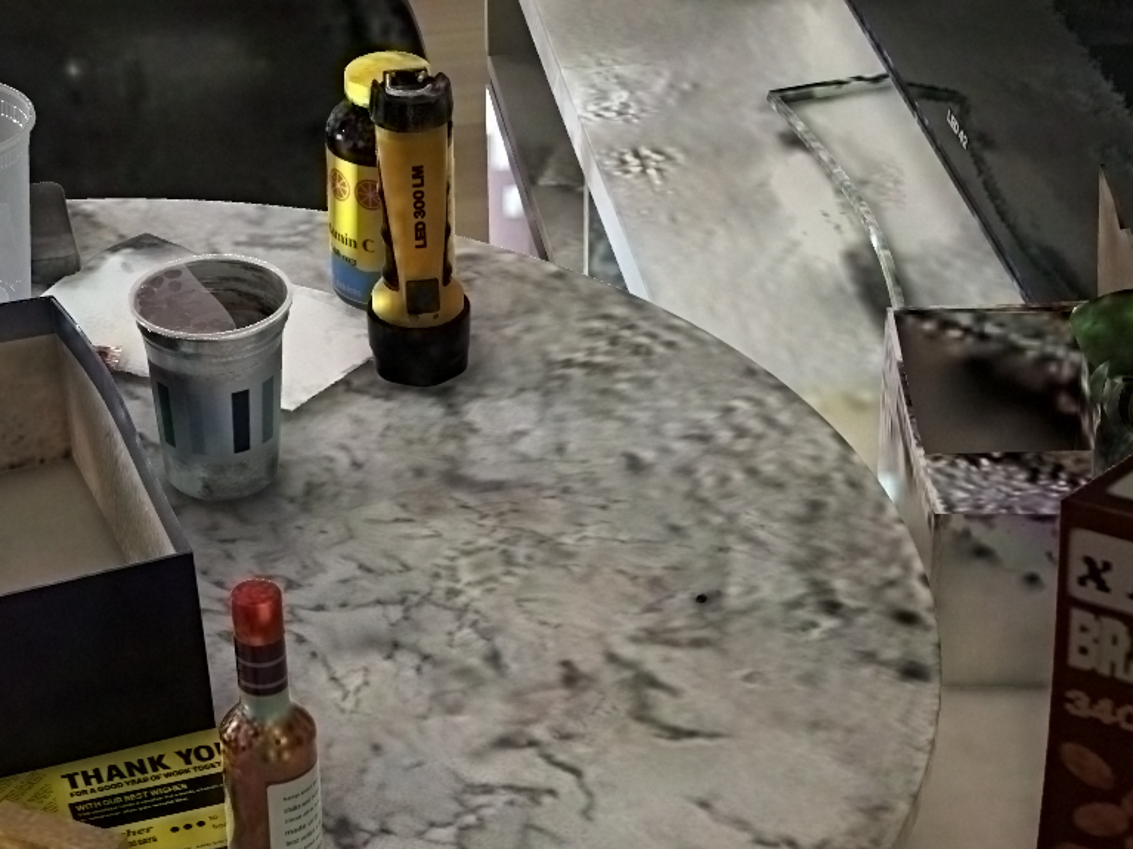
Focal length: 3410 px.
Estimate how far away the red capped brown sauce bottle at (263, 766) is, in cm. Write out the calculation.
Real size ≈ 4.8 cm
Edge pixels: (223, 769), (318, 762)
Size in pixels = sqrt((318 - 223)^2 + (769 - 762)^2) = 95 px
Depth = focal length * real size / size in pixels = 3410 * 4.8 / 95 = 172.3 cm
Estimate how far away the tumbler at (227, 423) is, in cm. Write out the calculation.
Real size ≈ 7.4 cm
Edge pixels: (158, 433), (280, 416)
Size in pixels = sqrt((280 - 158)^2 + (433 - 416)^2) = 123 px
Depth = focal length * real size / size in pixels = 3410 * 7.4 / 123 = 205.2 cm
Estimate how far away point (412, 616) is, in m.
1.972
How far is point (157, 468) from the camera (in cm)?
210.3
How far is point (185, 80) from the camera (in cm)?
269.2
